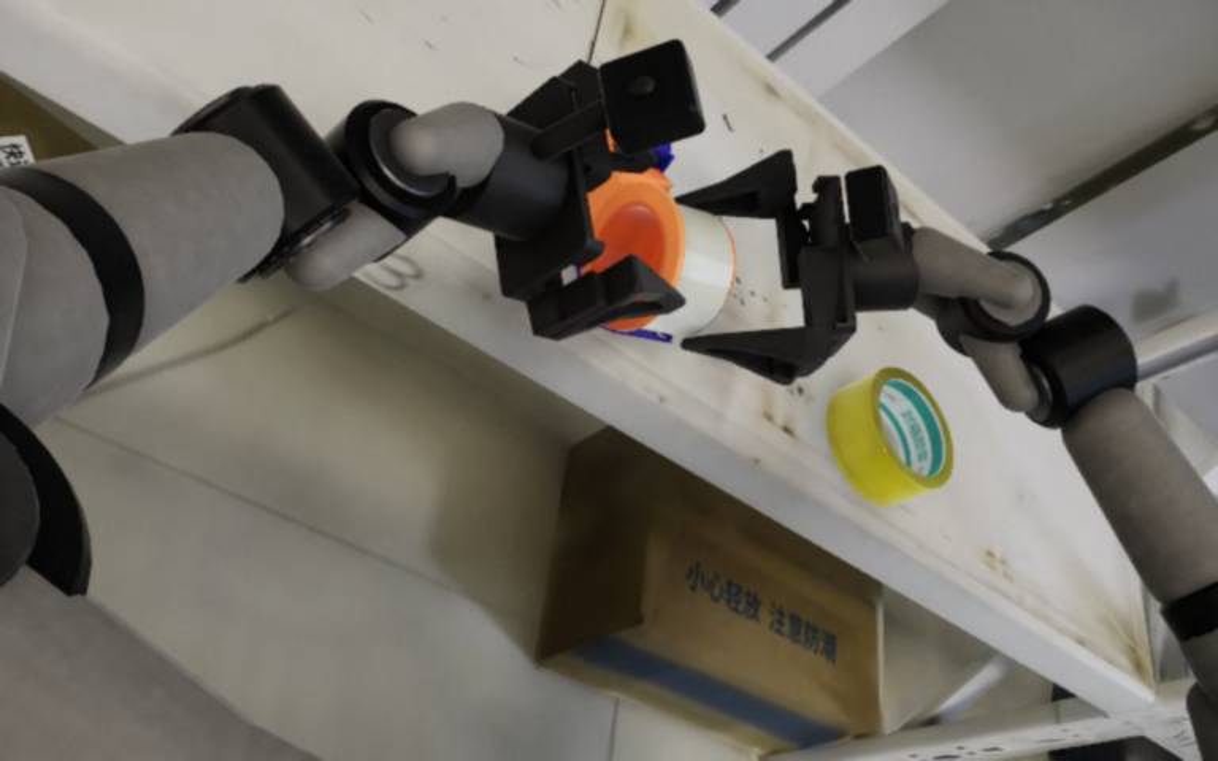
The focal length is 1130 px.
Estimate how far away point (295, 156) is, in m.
0.432
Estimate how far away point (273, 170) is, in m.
0.426
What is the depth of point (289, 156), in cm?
43.0
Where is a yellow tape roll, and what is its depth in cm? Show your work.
Position in the image: (849, 447)
Edges: (865, 377), (913, 497)
Size in the image = √((913 - 865)² + (497 - 377)²) = 129 px
Actual size ≈ 9.3 cm
Distance from the camera = focal length × actual size / size in the image = 1130 × 9.3 / 129 = 81.5 cm
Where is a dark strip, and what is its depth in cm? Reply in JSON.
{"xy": [1090, 186], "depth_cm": 121.6}
